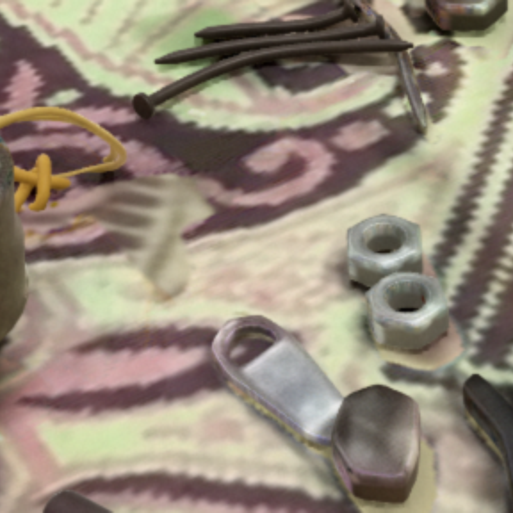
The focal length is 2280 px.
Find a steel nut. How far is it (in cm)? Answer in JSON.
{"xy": [376, 232], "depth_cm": 37.5}
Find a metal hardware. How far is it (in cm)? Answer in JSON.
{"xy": [371, 430], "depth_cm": 34.0}
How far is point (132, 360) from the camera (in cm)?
36.2
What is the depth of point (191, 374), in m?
0.359
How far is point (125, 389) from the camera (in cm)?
35.7
